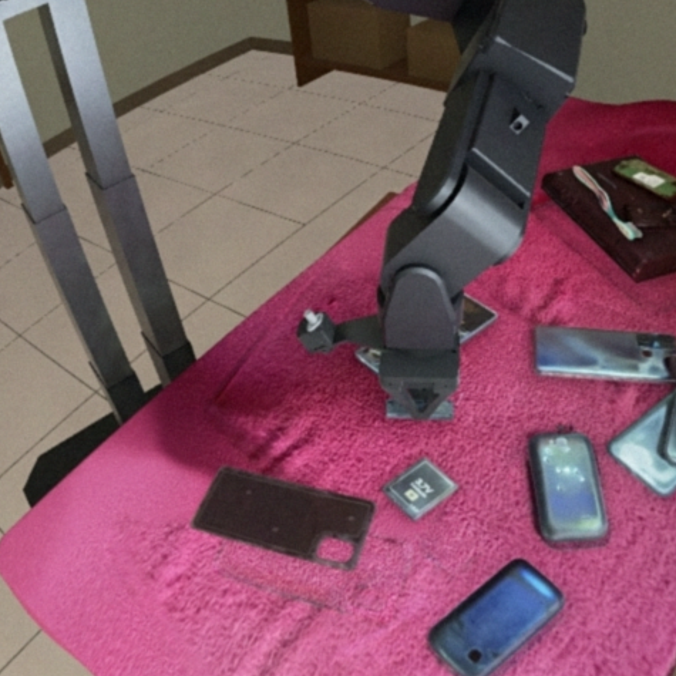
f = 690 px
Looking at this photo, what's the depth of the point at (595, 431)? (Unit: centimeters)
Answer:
63.7 cm
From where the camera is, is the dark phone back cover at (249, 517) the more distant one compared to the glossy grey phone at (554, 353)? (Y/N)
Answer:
N
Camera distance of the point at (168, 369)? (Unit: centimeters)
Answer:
101.8 cm
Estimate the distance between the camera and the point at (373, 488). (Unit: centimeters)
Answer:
62.2 cm
